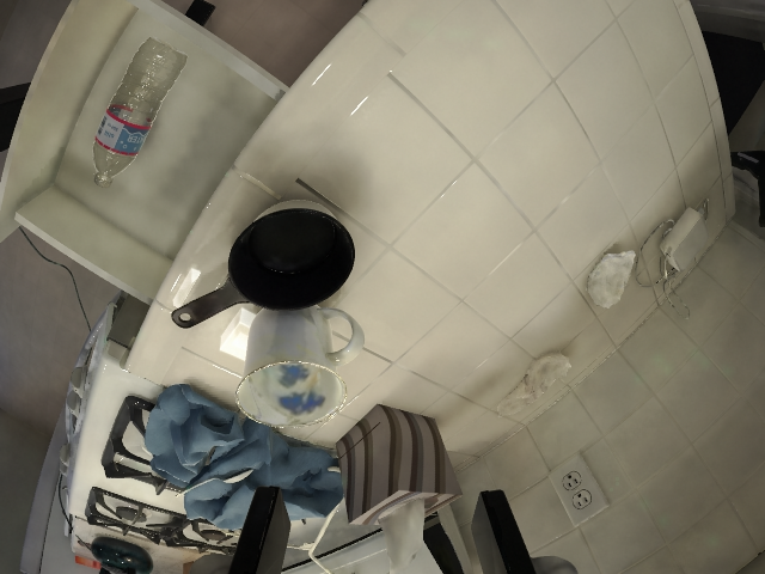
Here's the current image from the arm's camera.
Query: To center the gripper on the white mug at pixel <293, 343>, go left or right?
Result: Left
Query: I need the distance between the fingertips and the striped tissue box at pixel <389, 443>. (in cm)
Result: 33.3 centimetres
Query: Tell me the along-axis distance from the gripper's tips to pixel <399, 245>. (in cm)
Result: 25.1 centimetres
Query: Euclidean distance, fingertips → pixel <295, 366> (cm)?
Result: 26.0 centimetres
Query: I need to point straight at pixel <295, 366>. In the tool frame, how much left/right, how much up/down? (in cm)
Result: 8.6 centimetres left and 8.5 centimetres down
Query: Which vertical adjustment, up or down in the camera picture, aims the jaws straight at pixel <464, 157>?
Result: Up
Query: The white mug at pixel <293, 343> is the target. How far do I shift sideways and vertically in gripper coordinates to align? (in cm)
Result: 6.7 centimetres left and 2.7 centimetres down
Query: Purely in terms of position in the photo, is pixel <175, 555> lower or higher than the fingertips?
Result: Lower
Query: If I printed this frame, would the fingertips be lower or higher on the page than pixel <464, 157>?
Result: Lower
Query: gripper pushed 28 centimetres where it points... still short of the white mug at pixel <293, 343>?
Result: No
